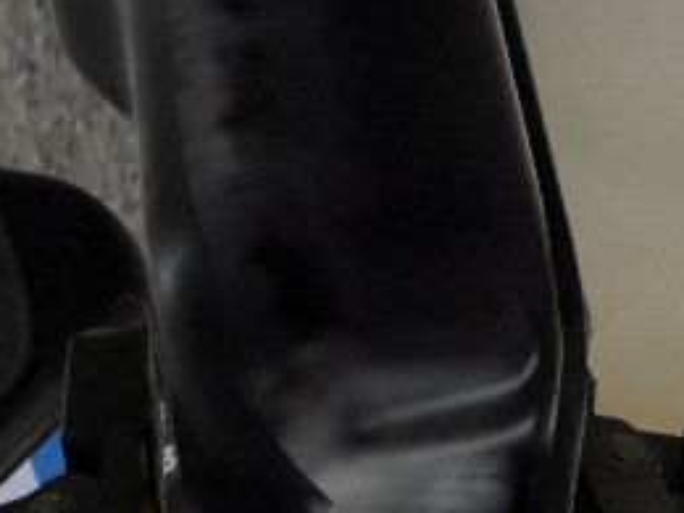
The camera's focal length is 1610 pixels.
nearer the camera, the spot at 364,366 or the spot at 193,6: the spot at 364,366
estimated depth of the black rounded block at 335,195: 12.2 centimeters
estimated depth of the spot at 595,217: 45.6 centimeters
